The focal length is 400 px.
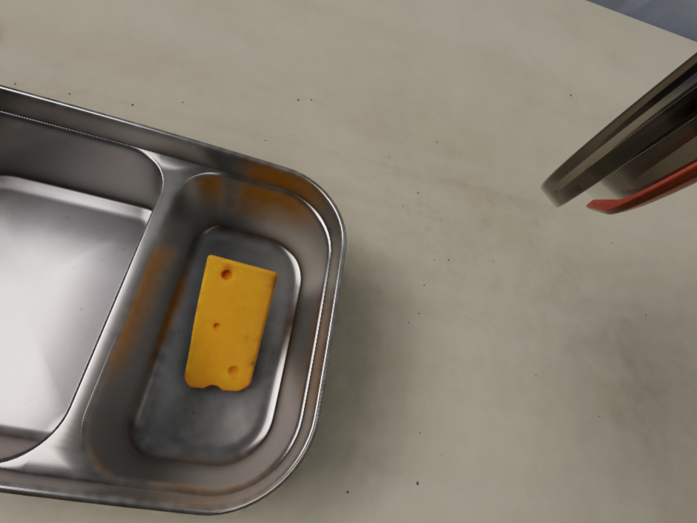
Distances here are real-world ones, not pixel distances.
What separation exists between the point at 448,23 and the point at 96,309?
40.0cm

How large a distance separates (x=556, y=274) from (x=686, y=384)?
0.122 meters

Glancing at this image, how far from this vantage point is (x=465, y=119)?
348 millimetres

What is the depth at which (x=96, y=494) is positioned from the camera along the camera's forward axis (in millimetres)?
129

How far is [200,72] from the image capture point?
28.7 cm

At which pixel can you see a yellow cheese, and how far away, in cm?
(235, 354), 20.2 cm

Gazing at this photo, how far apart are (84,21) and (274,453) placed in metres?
0.316

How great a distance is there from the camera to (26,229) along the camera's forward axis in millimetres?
210

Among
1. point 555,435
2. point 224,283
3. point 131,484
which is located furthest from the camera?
point 555,435

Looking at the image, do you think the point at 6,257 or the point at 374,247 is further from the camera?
the point at 374,247

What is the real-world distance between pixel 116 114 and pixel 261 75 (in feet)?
0.354

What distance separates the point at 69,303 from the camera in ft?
0.666

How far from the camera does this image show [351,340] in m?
0.242

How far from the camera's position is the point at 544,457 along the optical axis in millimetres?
248

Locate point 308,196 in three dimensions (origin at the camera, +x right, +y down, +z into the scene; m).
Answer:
(-0.021, -0.034, 0.207)

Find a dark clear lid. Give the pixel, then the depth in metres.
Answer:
(637, 143), 0.051 metres

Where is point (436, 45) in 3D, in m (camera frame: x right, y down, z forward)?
(0.083, -0.205, 0.377)

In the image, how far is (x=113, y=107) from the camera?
0.257m

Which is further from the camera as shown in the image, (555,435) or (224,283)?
(555,435)
